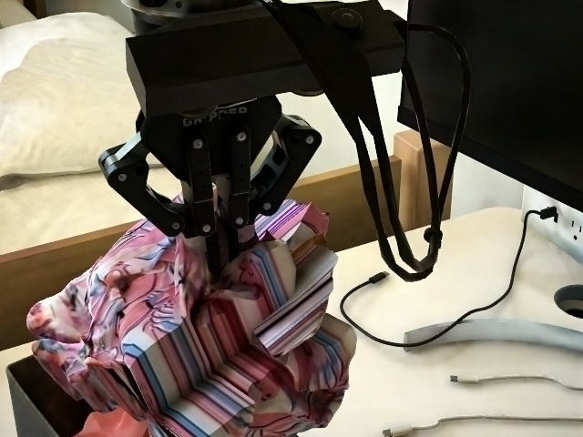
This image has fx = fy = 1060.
what's the real distance point (267,176) to point (326,157)
(Unit: centimeters)
119 cm

Depth comparison between the white cable at pixel (463,379) and point (516,251): which is farther?
Point (516,251)

Depth estimate for the black cable at pixel (377,277), please. (Unit: centimeters)
118 cm

